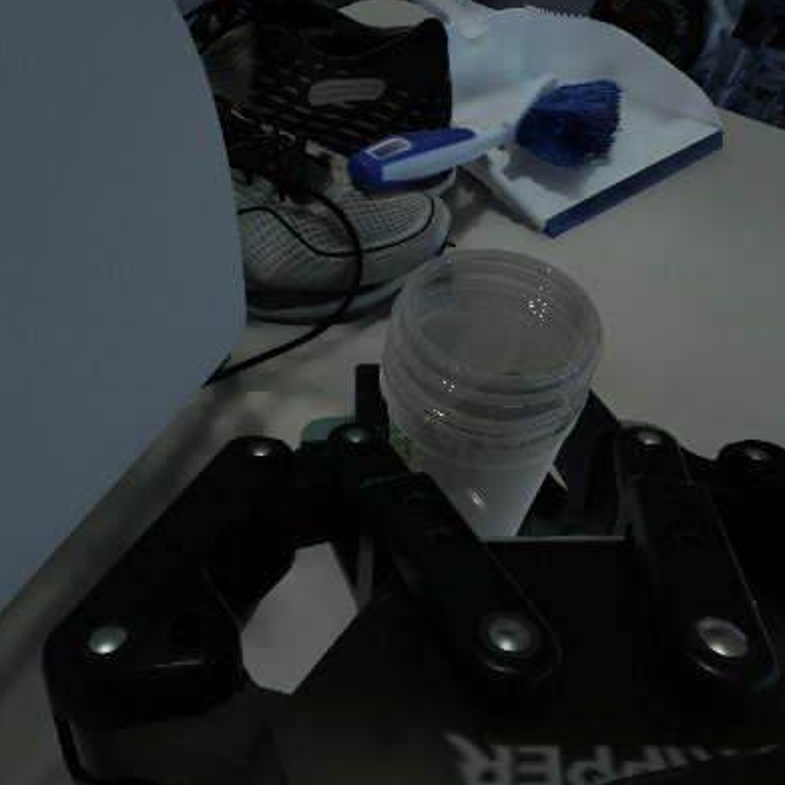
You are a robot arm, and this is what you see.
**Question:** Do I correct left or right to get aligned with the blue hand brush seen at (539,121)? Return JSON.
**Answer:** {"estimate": "right"}

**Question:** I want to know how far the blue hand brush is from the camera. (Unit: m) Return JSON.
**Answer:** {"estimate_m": 0.419}

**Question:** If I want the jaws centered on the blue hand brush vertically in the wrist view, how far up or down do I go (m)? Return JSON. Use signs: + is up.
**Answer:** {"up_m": 0.063}

